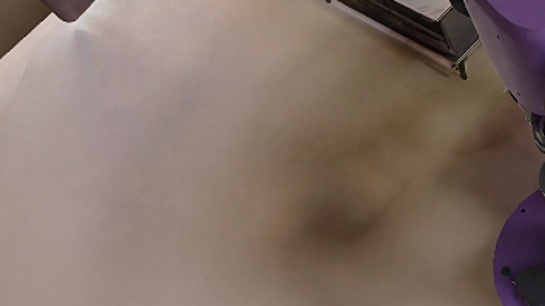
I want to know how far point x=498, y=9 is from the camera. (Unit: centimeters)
Its depth is about 77.1 cm.
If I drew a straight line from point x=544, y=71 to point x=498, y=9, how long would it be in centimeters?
Estimated: 10.2 cm.
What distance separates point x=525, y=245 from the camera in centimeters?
It's roughly 154.5 cm from the lens.
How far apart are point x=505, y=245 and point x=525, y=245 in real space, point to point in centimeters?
5.7 cm
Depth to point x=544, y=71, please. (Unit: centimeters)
Looks like 75.2 cm.
